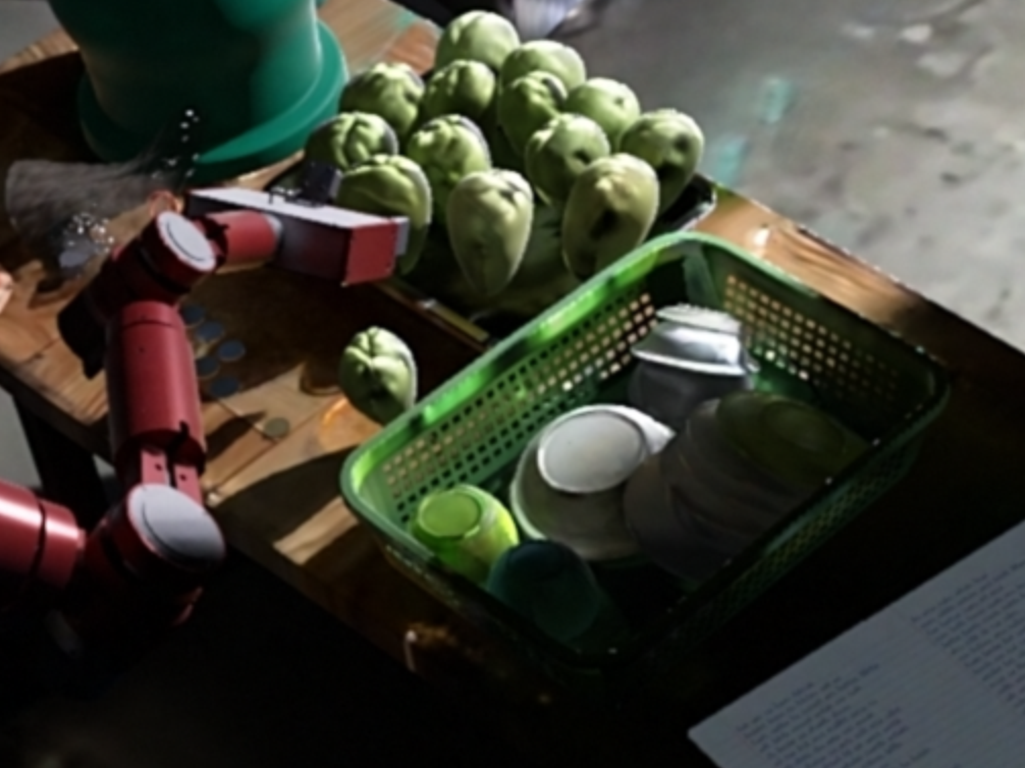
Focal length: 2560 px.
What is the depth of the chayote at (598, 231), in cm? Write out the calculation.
Real size ≈ 11.2 cm
Opposite edges: (575, 278), (635, 159)
Size in the image = √((635 − 575)² + (278 − 159)²) = 133 px
Distance from the camera = focal length × real size / size in the image = 2560 × 11.2 / 133 = 215.6 cm
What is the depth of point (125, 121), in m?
2.350
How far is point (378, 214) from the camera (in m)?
2.107
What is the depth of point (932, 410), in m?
1.879
